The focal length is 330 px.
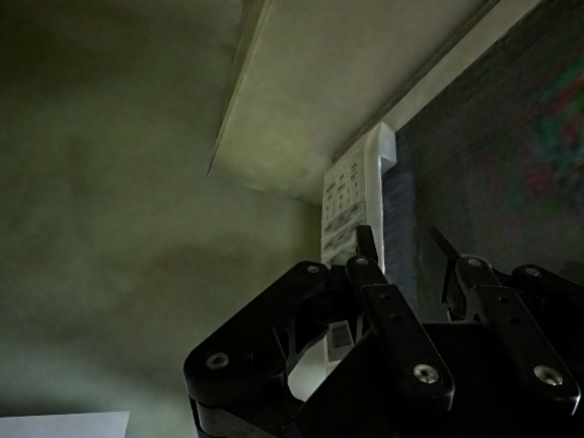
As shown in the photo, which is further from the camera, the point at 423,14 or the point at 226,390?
the point at 423,14

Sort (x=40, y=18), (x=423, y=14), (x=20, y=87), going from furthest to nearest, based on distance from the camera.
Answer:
(x=40, y=18) > (x=20, y=87) > (x=423, y=14)

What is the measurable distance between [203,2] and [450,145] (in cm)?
66.9

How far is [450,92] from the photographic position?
0.267m

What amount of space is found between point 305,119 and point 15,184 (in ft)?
1.134

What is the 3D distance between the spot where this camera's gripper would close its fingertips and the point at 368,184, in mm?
158

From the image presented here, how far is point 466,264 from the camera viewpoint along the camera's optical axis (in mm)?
114

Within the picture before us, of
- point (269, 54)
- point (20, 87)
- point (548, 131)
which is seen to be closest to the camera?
point (548, 131)

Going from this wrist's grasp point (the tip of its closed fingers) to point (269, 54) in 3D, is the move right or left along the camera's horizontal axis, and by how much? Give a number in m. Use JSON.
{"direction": "left", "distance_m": 0.074}

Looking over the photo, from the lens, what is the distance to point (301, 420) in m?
0.066

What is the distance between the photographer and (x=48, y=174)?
0.437 m

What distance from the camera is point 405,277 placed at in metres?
0.264

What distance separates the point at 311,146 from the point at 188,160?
200 mm

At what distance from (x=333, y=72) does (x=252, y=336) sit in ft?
1.055

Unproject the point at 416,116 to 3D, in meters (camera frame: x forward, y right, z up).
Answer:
(0.304, 0.121, 0.100)

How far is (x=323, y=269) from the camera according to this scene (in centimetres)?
11.6

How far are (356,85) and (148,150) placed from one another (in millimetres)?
319

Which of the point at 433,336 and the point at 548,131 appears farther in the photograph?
the point at 548,131

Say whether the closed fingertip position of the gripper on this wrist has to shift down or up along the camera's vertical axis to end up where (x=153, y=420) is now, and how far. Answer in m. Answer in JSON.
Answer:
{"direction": "down", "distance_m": 0.202}

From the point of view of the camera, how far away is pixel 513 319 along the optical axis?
8.0cm

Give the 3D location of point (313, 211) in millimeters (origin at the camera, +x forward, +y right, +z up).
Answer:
(577, 42, 14)

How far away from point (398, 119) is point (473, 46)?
94mm

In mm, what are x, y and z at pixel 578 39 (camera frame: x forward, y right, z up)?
(175, 170, 107)

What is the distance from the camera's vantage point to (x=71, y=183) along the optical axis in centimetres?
44.3

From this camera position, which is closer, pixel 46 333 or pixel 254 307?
pixel 254 307

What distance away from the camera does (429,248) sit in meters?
0.148

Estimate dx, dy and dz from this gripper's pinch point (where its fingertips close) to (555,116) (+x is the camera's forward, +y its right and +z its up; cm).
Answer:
(1.3, 10.4, 7.4)
